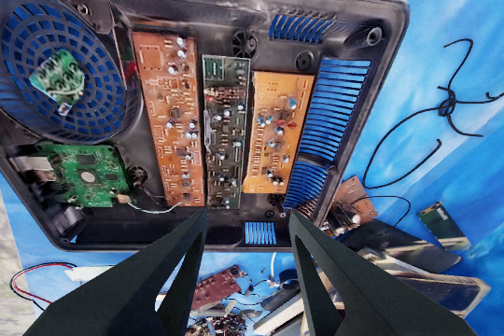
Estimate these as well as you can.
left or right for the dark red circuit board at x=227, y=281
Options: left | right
left
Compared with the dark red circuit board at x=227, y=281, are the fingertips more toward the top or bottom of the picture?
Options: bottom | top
top
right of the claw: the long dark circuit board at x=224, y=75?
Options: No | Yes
No
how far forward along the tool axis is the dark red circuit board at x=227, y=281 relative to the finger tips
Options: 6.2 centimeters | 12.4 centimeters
12.4 centimeters
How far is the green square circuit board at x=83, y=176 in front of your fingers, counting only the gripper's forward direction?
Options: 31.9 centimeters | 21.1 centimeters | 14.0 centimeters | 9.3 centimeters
9.3 centimeters
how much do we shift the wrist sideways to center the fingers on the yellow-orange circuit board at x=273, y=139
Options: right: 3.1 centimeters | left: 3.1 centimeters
right: 3.1 centimeters
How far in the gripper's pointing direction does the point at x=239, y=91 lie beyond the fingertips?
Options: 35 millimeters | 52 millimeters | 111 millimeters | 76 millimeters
111 millimeters
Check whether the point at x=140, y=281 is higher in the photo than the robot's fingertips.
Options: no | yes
no
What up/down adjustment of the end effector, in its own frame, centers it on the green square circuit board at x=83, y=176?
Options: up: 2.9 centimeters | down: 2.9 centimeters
down: 2.9 centimeters
